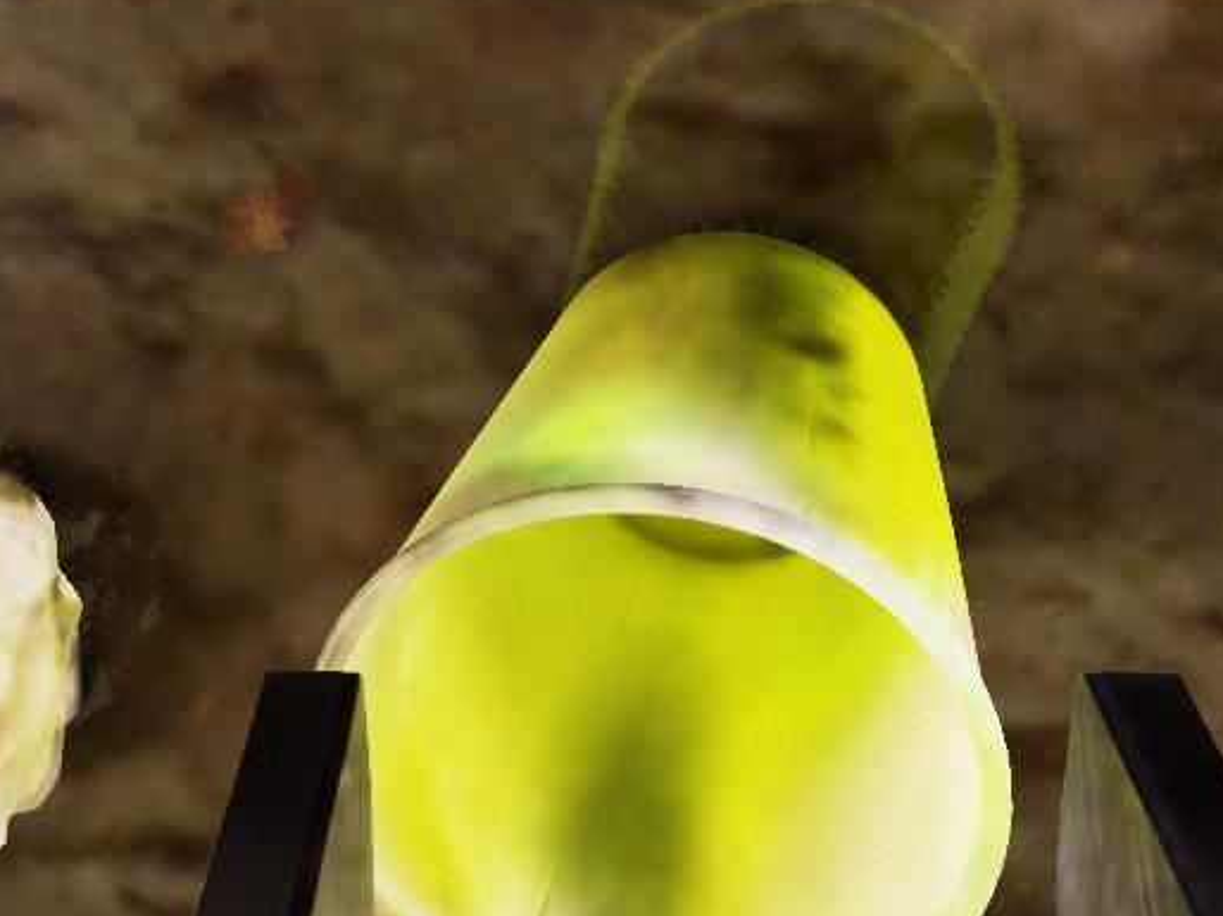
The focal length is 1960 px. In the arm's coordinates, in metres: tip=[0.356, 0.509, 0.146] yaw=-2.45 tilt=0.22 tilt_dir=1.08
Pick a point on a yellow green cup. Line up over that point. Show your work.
Yellow green cup: pixel (710, 736)
Spot straight below the gripper: (869, 72)
Offset right in the image: about -0.015 m
Offset up in the image: about -0.087 m
Image right, in the arm's axes = (cos(yaw), sin(yaw)) = (cos(-2.45), sin(-2.45)) = (-0.770, -0.638)
Image up, in the arm's axes = (-sin(yaw), cos(yaw)) = (0.638, -0.770)
Move = offset right * image right + offset up * image up = -0.015 * (-0.770, -0.638) + (-0.087) * (0.638, -0.770) = (-0.044, 0.077) m
Target = tip + move = (0.356, 0.509) + (-0.044, 0.077) = (0.312, 0.586) m
Distance to move = sqrt((-0.044)^2 + 0.077^2) = 0.089 m
Lined up to begin with (within 0.02 m)? 0.089 >= 0.02, so no
